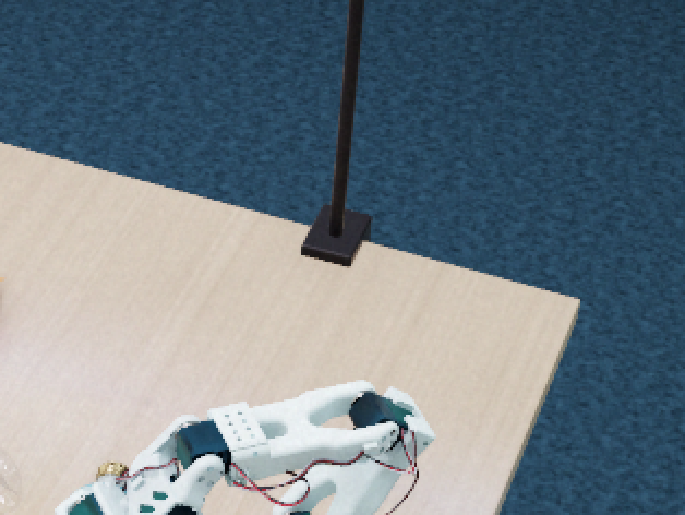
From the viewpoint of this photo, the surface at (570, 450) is 3.0 m away.
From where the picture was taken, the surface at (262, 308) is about 2.1 m away.
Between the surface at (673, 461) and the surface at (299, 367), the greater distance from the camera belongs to the surface at (673, 461).
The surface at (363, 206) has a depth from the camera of 3.3 m.
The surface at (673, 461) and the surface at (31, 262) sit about 1.2 m from each other.
